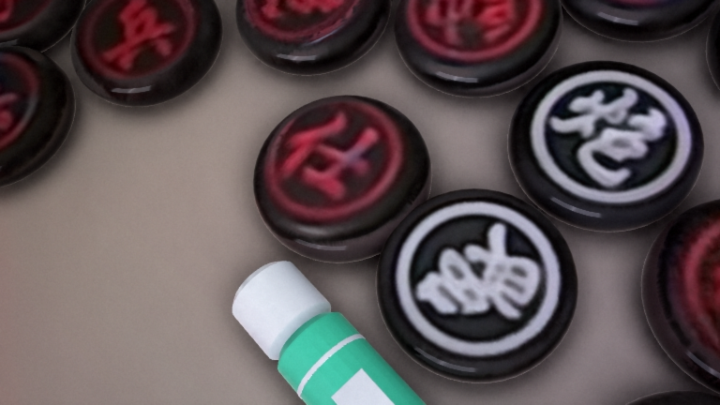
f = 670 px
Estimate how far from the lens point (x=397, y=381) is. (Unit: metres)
0.139
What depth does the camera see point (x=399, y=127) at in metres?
0.168
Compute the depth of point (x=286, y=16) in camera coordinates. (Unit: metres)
0.188
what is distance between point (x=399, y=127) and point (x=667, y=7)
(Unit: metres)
0.075
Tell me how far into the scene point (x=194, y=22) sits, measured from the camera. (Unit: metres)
0.192
